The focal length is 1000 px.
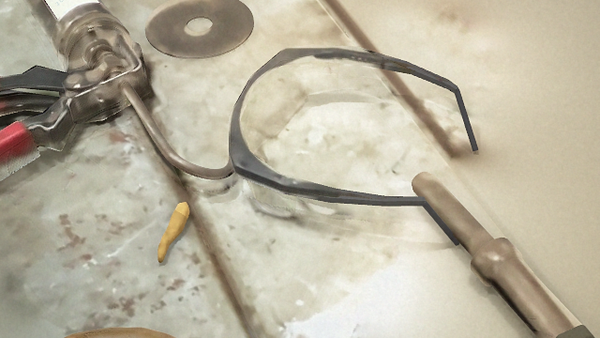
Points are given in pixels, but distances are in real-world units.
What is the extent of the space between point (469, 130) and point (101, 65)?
0.275 meters

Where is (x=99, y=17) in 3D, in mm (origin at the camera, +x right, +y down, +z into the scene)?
(-150, -114, 748)

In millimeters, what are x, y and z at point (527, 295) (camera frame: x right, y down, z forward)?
(135, 75, 593)

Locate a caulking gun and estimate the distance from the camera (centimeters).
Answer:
(88,56), 75.6 centimeters

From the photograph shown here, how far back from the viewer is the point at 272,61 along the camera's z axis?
0.724 meters

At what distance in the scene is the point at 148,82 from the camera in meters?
0.760

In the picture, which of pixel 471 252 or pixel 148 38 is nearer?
pixel 471 252

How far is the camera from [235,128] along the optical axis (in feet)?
2.211

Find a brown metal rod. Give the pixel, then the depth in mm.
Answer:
(535, 308), 587 mm

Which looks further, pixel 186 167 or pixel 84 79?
pixel 84 79

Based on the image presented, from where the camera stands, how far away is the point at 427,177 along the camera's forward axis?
0.672 meters

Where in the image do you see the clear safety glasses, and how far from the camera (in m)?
[251, 112], 0.712 m

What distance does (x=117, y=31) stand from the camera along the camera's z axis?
0.765m

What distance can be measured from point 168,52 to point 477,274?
331 mm

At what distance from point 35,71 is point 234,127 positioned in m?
0.178

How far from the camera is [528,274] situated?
0.604 meters

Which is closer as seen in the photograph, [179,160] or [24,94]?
[179,160]

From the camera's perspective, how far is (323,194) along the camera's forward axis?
2.074 feet

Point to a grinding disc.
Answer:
(171,38)

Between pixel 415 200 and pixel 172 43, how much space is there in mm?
289

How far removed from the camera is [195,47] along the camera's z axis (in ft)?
2.673
